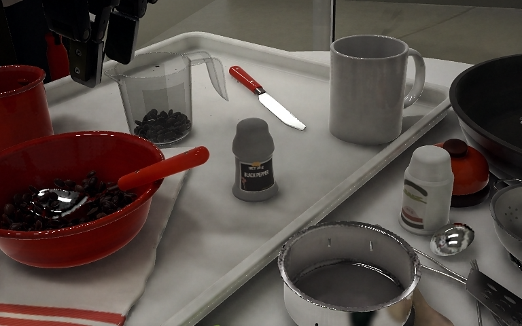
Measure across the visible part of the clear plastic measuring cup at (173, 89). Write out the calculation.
Real size ≈ 12.0 cm
Endpoints: (124, 112), (223, 68)
Size in the image = sqrt((223 - 124)^2 + (112 - 68)^2) = 108 px
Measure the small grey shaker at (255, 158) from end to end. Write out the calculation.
Real size ≈ 7.8 cm
Endpoints: (255, 117), (255, 202)
Size in the image = 202 - 117 = 85 px
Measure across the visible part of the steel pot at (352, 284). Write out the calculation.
Real size ≈ 9.6 cm
Endpoints: (279, 273), (421, 273)
Size in the image = 421 - 279 = 142 px
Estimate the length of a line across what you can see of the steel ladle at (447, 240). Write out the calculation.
Real size ≈ 3.6 cm
Endpoints: (430, 249), (472, 228)
Size in the image = sqrt((472 - 430)^2 + (249 - 228)^2) = 47 px
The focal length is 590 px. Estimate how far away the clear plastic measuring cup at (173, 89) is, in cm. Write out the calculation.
Distance = focal length * real size / size in the image = 590 * 12.0 / 108 = 65.6 cm
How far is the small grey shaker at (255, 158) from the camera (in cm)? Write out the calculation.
Distance = focal length * real size / size in the image = 590 * 7.8 / 85 = 54.1 cm
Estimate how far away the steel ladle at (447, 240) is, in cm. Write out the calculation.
Distance = focal length * real size / size in the image = 590 * 3.6 / 47 = 45.2 cm
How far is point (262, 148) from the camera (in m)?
0.52
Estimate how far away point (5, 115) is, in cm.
60.0
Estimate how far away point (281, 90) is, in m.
0.78
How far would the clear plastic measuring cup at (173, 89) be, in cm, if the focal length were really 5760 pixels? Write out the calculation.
Distance = focal length * real size / size in the image = 5760 * 12.0 / 108 = 640.0 cm
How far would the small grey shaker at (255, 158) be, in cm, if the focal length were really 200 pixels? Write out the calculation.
Distance = focal length * real size / size in the image = 200 * 7.8 / 85 = 18.4 cm
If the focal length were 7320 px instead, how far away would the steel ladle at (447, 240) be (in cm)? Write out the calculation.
Distance = focal length * real size / size in the image = 7320 * 3.6 / 47 = 560.7 cm
